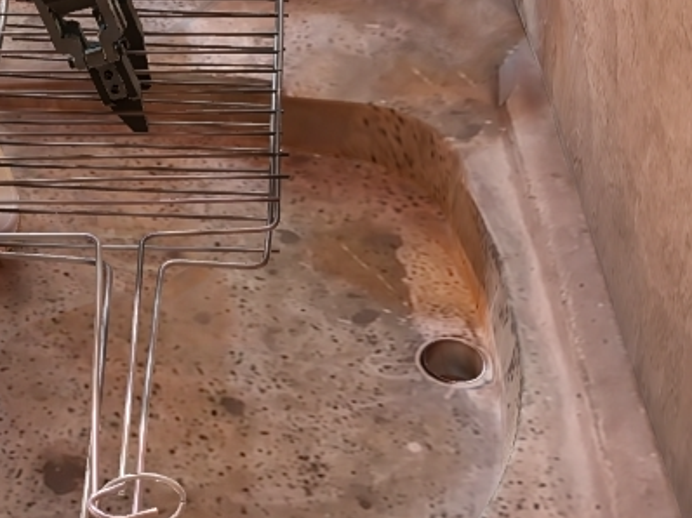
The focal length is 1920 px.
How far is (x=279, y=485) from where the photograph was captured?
1083 millimetres

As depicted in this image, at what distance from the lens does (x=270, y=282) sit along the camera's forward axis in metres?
1.218

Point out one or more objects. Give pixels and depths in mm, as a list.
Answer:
- wire grill rack (275, 124): 1053 mm

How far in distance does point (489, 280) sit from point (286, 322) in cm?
13.2

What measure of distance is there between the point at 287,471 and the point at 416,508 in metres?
0.076

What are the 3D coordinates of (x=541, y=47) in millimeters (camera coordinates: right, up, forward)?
(135, 146, 1322)

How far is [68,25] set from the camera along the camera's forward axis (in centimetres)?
103.3

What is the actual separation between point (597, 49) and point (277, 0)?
0.651 ft

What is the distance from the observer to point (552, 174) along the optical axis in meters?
1.246

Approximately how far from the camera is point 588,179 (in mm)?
1202

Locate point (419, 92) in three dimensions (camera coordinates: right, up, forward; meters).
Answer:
(0.051, 0.114, 1.321)

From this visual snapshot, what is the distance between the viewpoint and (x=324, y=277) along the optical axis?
1.232 m

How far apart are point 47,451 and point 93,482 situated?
0.222m

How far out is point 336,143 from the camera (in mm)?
1323

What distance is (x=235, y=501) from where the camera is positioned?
1.068 metres
